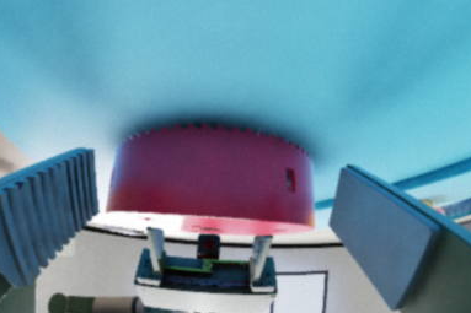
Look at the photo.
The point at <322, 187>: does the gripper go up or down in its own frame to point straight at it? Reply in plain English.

Move the gripper down.

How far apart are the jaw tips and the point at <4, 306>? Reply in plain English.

I'd put it at 0.361 metres.

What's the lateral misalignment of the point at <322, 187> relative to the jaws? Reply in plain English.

Roughly 0.080 metres right for the point at <322, 187>.

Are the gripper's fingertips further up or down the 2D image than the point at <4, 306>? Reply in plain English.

The gripper's fingertips are further up in the 2D image.

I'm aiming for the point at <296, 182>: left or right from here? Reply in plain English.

Easy: right.

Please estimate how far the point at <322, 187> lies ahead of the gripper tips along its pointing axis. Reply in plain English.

0.089 metres in the pointing direction.

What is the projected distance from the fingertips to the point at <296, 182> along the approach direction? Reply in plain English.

0.018 metres or so.

